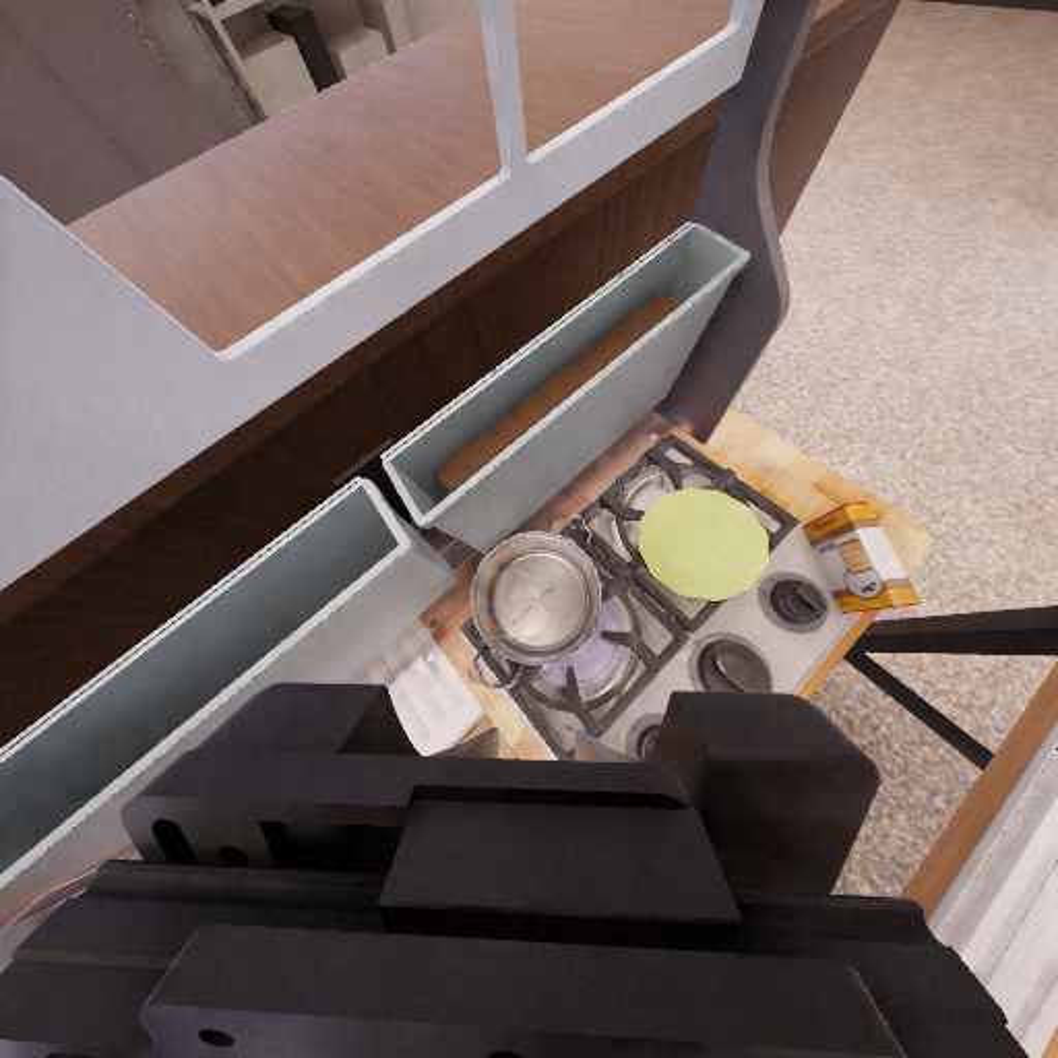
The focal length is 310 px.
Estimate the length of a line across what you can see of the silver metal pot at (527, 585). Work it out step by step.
Real size ≈ 9.7 cm
Opposite edges: (471, 606), (600, 598)
Size in the image = √((600 - 471)² + (606 - 598)²) = 129 px
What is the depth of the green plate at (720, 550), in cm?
23.6
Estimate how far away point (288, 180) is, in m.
0.33
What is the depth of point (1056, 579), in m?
0.69
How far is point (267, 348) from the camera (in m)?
0.10
